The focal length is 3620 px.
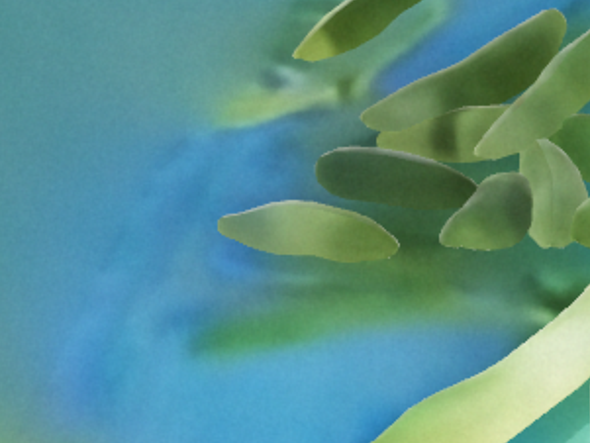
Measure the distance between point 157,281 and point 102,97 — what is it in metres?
0.055

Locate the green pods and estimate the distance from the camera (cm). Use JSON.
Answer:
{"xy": [404, 122], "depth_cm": 45.6}

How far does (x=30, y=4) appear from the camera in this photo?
52.0cm

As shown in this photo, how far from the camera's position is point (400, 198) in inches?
17.46

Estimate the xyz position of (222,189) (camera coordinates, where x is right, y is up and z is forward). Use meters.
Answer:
(-0.009, 0.004, 0.453)

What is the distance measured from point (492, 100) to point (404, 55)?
31 millimetres

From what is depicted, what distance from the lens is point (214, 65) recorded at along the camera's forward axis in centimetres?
49.2

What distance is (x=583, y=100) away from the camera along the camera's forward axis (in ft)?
1.503

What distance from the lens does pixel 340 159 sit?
1.463ft

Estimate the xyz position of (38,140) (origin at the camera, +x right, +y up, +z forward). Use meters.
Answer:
(-0.033, 0.011, 0.473)

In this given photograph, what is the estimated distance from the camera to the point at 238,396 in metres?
0.418

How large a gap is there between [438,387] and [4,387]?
51mm

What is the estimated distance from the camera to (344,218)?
0.433 meters

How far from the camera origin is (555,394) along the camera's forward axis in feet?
1.357
